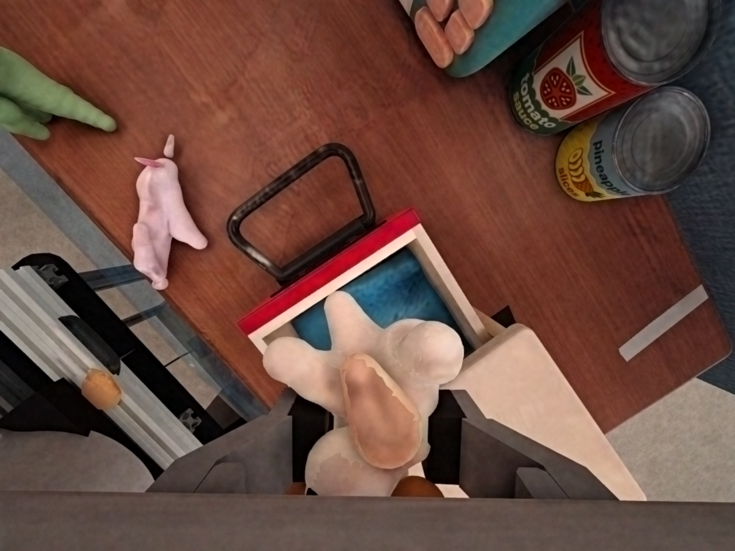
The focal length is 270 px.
> Tell me the distance from the camera to the green plush toy seen at (35, 92). Report lengths in millimeters.
Approx. 167 millimeters.
> the depth at the open drawer seen at (262, 328)? Report lengths in millimeters.
Approx. 147 millimeters.
> What is the depth value of pixel (173, 365)? Report lengths in millimeters.
Approx. 922 millimeters.
> How far away from the viewer does the pink plush toy seen at (151, 231) sit? Report lengths in millimeters.
Approx. 197 millimeters.
> Give me the range from the camera to pixel (205, 126). Report lengths in millimeters.
Approx. 204 millimeters.
> Distance, the pink plush toy seen at (151, 231) to the pineapple can seen at (623, 160)? Report lengths in millimeters.
Approx. 325 millimeters.
> Tell me the distance from the camera to pixel (250, 70). Report lengths in millimeters.
Approx. 199 millimeters.
> Could you estimate how far the pineapple can seen at (623, 160) is from the camera? Report lengths in millimeters.
Approx. 175 millimeters.
